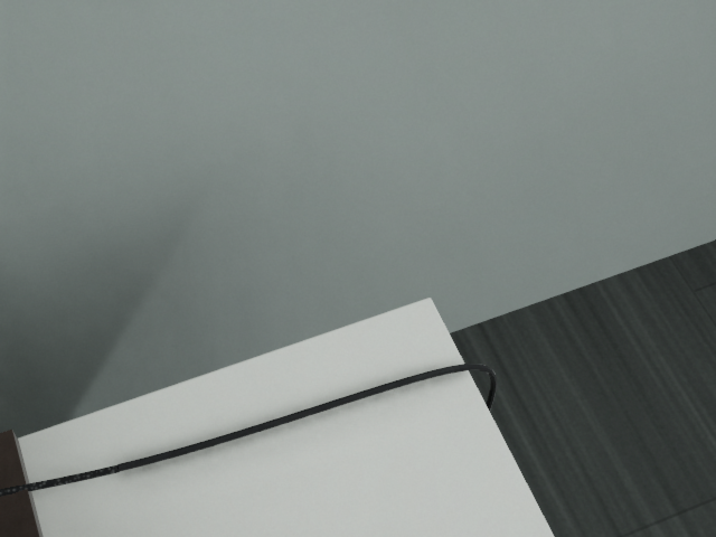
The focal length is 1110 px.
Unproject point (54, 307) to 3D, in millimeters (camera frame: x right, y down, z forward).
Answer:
(-338, 43, 1239)

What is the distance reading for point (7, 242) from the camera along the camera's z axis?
1.122 metres

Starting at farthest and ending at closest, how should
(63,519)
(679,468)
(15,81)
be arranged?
(679,468)
(15,81)
(63,519)

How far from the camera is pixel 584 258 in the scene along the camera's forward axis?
164.5 cm

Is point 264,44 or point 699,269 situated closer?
point 264,44

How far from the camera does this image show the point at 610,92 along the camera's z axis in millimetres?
1323

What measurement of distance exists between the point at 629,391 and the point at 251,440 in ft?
3.066

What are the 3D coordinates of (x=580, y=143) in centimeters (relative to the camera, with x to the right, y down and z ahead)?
(27.7, -15.6, 138.8)

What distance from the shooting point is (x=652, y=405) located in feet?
5.265

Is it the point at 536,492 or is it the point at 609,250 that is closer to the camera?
the point at 536,492

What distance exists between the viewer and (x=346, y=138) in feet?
3.934

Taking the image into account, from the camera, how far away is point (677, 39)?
1290mm

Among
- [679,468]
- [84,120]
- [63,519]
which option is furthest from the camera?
[679,468]

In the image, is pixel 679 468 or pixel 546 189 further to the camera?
pixel 679 468

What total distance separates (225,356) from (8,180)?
0.486 m

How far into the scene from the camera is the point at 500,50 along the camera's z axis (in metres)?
1.182

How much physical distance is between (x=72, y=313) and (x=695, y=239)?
98.1 cm

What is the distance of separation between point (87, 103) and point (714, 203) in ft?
3.330

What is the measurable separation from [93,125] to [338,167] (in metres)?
0.299

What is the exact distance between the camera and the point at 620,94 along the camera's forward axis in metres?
1.335

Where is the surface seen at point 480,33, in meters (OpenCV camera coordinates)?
(0.126, -0.243, 1.146)

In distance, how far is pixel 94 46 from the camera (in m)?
0.963

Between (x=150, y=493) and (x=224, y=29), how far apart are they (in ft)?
1.425
